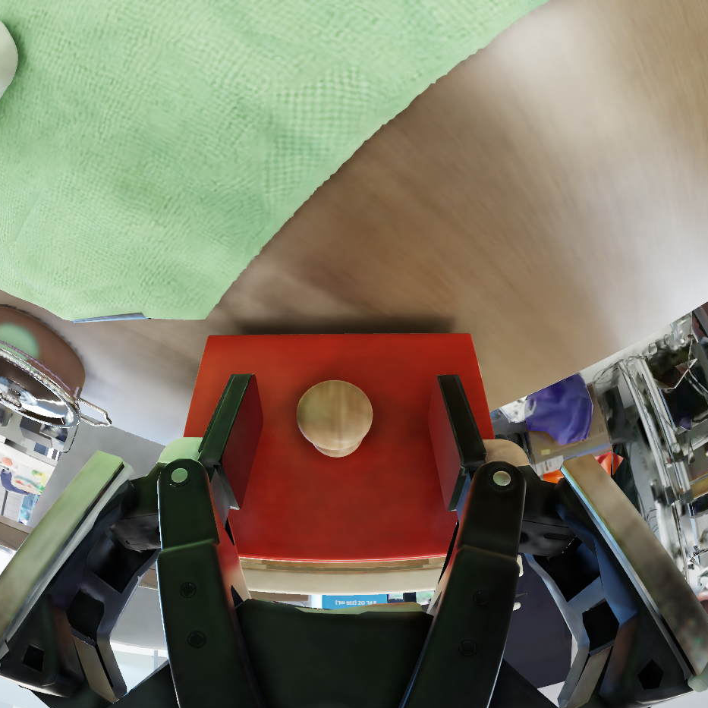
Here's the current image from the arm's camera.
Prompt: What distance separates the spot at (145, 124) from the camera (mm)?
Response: Depth: 80 mm.

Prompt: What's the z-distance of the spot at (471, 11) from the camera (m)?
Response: 0.057 m from the camera.

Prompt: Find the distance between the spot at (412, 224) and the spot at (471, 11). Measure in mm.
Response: About 72 mm, straight-line.

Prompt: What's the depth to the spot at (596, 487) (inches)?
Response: 2.4 in from the camera.

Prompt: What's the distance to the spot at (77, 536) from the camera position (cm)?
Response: 5.3 cm or so.

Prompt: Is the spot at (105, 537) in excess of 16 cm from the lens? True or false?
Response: False

